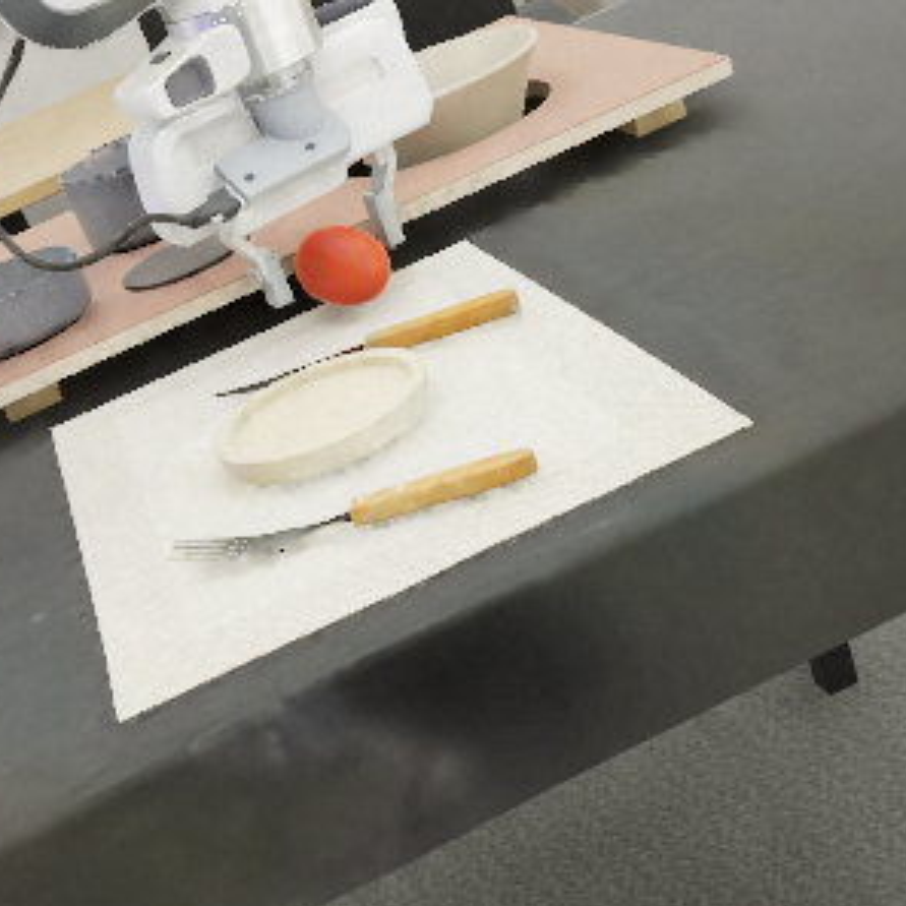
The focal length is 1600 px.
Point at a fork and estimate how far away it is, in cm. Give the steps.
Position in the image: (453, 486)
Opposite edges: (176, 561), (536, 463)
Size in the image = √((536 - 176)² + (561 - 463)²) = 373 px
True size ≈ 18.3 cm
Depth = focal length × true size / size in the image = 1600 × 18.3 / 373 = 78.5 cm
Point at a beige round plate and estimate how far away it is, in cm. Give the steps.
Position in the image: (285, 446)
Opposite edges: (224, 466), (427, 365)
Size in the image = √((427 - 224)² + (466 - 365)²) = 227 px
True size ≈ 12.5 cm
Depth = focal length × true size / size in the image = 1600 × 12.5 / 227 = 88.1 cm
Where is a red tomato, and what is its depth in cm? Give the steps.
Position in the image: (324, 254)
Opposite edges: (295, 266), (390, 266)
Size in the image = 390 - 295 = 95 px
True size ≈ 6.3 cm
Depth = focal length × true size / size in the image = 1600 × 6.3 / 95 = 106.1 cm
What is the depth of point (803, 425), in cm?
70.9
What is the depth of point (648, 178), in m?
1.086
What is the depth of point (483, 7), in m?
2.070
